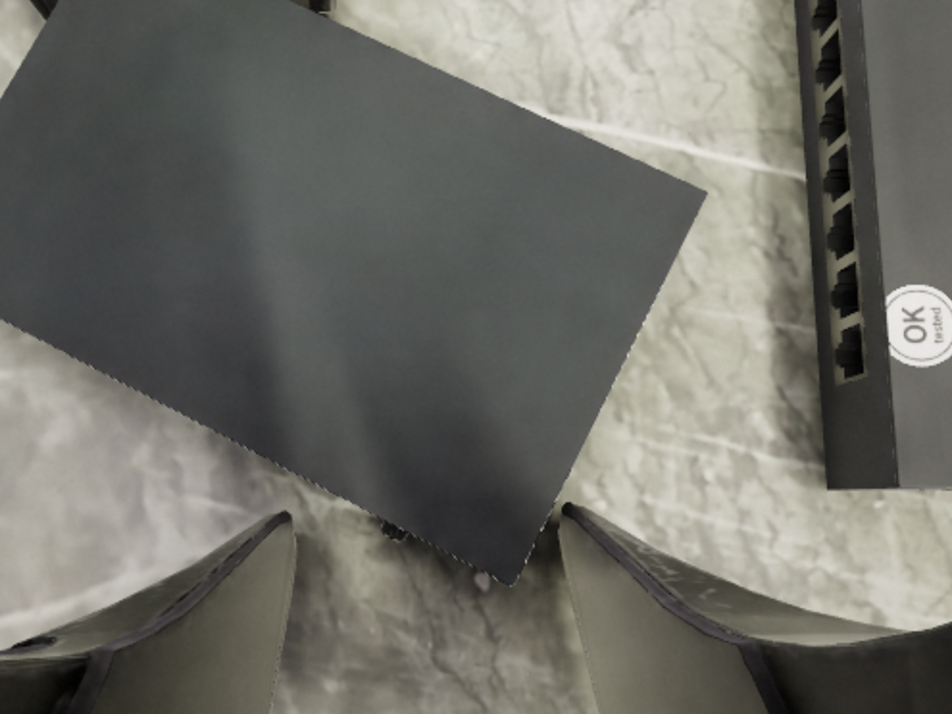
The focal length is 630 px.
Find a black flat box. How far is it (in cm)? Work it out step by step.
Location: (364, 195)
Edges: (2, 94), (608, 394)
Span in pixels = sqrt((608 - 2)^2 + (394 - 94)^2) = 676 px
Physical span ≈ 15.8 cm
Distance from the camera = focal length * physical span / span in pixels = 630 * 15.8 / 676 = 14.7 cm
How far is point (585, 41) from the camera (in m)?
0.172
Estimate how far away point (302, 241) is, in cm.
14.3
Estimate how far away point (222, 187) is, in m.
0.145
